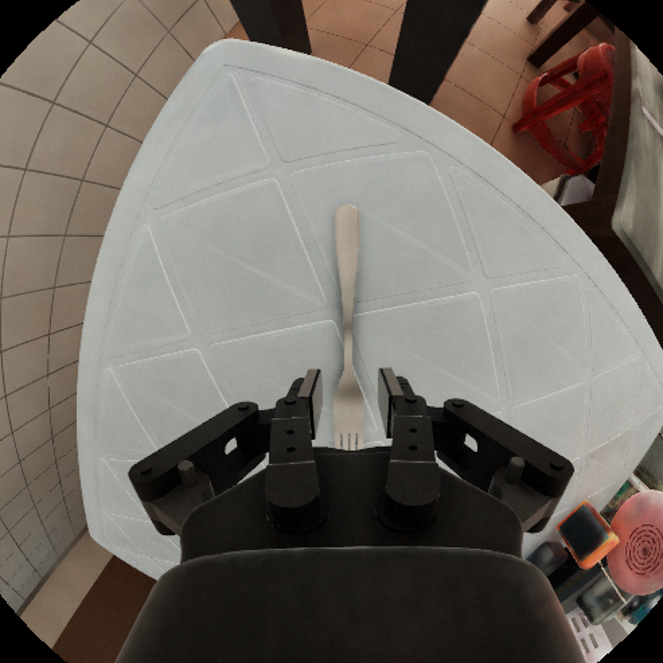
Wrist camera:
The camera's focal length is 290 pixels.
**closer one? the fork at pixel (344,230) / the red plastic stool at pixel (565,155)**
The fork.

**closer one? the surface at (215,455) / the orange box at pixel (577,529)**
The surface at (215,455).

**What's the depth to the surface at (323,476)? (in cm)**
7.1 centimetres.

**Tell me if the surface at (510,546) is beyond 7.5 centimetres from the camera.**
No.

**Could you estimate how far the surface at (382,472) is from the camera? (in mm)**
71 millimetres.

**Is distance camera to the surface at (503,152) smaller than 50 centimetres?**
No.

